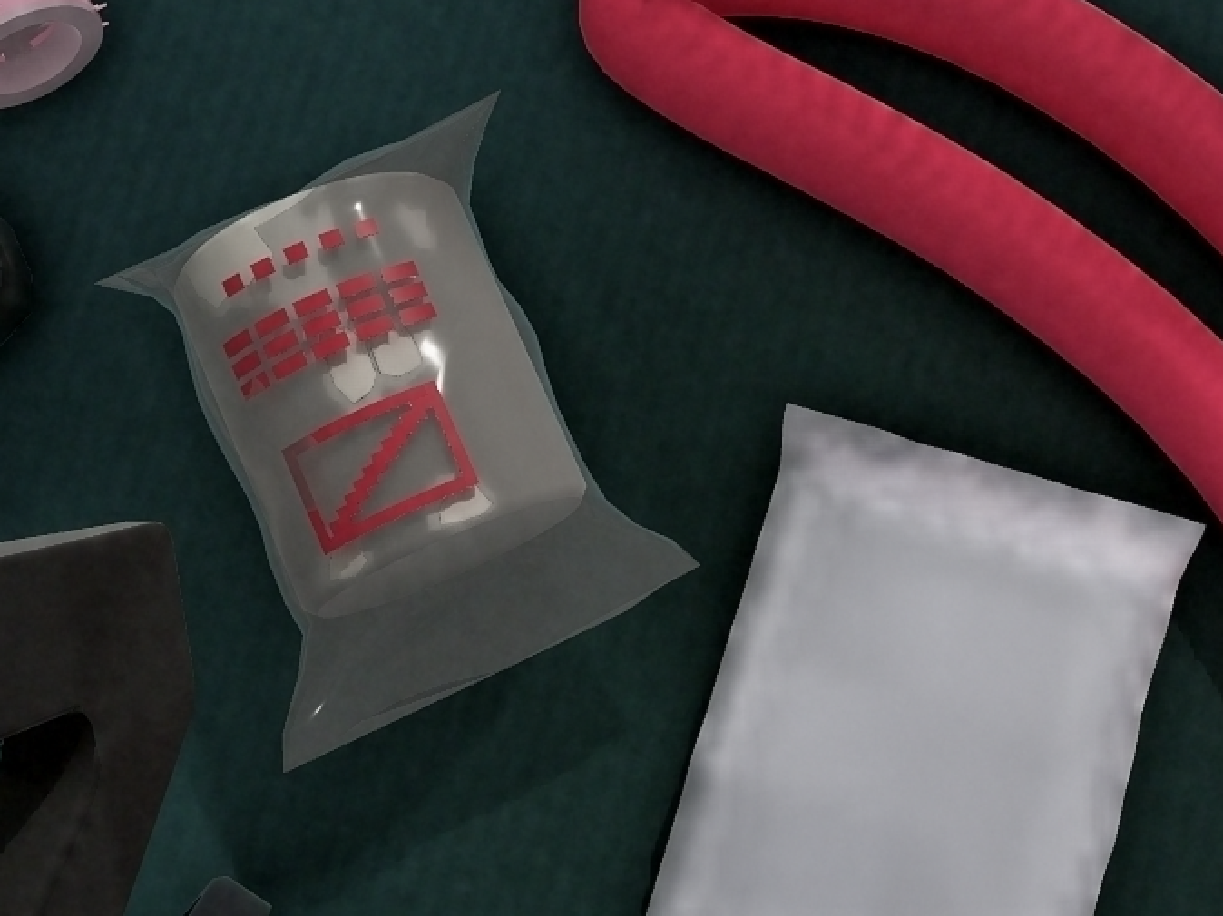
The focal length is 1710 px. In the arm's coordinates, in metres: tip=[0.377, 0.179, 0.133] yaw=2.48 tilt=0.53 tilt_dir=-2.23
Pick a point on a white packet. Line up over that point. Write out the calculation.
White packet: at (958, 710)
Going straight down, the gripper lands at: (771, 621)
Error right in the picture ≈ 0.022 m
Error up in the picture ≈ -0.011 m
Picture right, in the arm's axes = (cos(yaw), sin(yaw)) = (cos(2.48), sin(2.48)) = (-0.789, 0.614)
Picture up, in the arm's axes = (-sin(yaw), cos(yaw)) = (-0.614, -0.789)
Move = error right × picture right + error up × picture up = 0.022 × (-0.789, 0.614) + (-0.011) × (-0.614, -0.789) = (-0.011, 0.022) m
Goal = tip + move = (0.377, 0.179) + (-0.011, 0.022) = (0.366, 0.201) m
Distance to move = √((-0.011)² + 0.022²) = 0.025 m
Lined up before the move (within 0.02 m)? 0.025 ≥ 0.02, so no
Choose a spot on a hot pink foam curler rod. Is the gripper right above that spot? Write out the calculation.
Hot pink foam curler rod: at (1220, 156)
Going straight down, the gripper lands at: (771, 621)
Error right in the picture ≈ 0.055 m
Error up in the picture ≈ 0.056 m
Picture right, in the arm's axes = (cos(yaw), sin(yaw)) = (cos(2.48), sin(2.48)) = (-0.789, 0.614)
Picture up, in the arm's axes = (-sin(yaw), cos(yaw)) = (-0.614, -0.789)
Move = error right × picture right + error up × picture up = 0.055 × (-0.789, 0.614) + 0.056 × (-0.614, -0.789) = (-0.078, -0.010) m
Goal = tip + move = (0.377, 0.179) + (-0.078, -0.010) = (0.299, 0.169) m
Distance to move = √((-0.078)² + (-0.010)²) = 0.079 m
Lined up (within 0.02 m)? 0.079 ≥ 0.02, so no
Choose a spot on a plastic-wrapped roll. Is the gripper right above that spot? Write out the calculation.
Plastic-wrapped roll: at (351, 477)
Going straight down, the gripper lands at: (771, 621)
Error right in the picture ≈ -0.044 m
Error up in the picture ≈ 0.015 m
Picture right, in the arm's axes = (cos(yaw), sin(yaw)) = (cos(2.48), sin(2.48)) = (-0.789, 0.614)
Picture up, in the arm's axes = (-sin(yaw), cos(yaw)) = (-0.614, -0.789)
Move = error right × picture right + error up × picture up = -0.044 × (-0.789, 0.614) + 0.015 × (-0.614, -0.789) = (0.026, -0.039) m
Goal = tip + move = (0.377, 0.179) + (0.026, -0.039) = (0.403, 0.140) m
Distance to move = √(0.026² + (-0.039)²) = 0.047 m
Lined up (within 0.02 m)? 0.047 ≥ 0.02, so no
